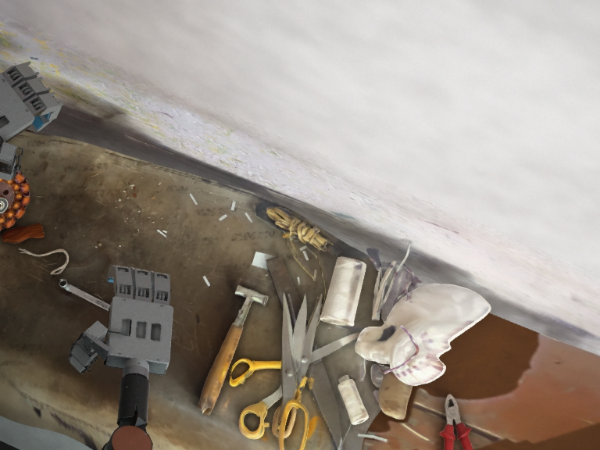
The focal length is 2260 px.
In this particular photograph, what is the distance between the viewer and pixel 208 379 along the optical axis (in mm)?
3837

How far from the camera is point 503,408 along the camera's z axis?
12.677ft

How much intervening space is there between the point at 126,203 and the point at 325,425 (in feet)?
1.71

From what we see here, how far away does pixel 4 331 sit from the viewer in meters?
3.89

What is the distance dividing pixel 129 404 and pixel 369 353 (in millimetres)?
471

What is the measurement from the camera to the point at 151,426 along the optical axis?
3888 millimetres

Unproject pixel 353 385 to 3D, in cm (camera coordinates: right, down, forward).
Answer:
(9.1, 27.2, 383.8)

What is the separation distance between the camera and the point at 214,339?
12.741 feet

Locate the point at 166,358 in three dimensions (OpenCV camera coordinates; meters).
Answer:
(-0.215, 0.215, 3.629)

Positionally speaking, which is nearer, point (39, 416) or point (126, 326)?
point (126, 326)

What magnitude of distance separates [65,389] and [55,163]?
1.294 ft

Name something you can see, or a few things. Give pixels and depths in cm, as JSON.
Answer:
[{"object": "large white thread spool", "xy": [344, 287], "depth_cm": 384.7}, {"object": "large yellow handled scissors", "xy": [292, 357], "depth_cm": 385.4}, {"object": "flat dark grey strip", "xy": [326, 394], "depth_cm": 385.1}, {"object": "hammer", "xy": [223, 366], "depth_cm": 384.3}, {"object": "silver wrench", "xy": [97, 301], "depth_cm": 388.9}]

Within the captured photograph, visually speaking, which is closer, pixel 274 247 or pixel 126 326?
pixel 126 326

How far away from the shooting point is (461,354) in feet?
12.76

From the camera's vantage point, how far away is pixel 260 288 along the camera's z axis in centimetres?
390.8

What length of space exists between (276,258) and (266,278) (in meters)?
0.04

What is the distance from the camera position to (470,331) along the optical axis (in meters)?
3.90
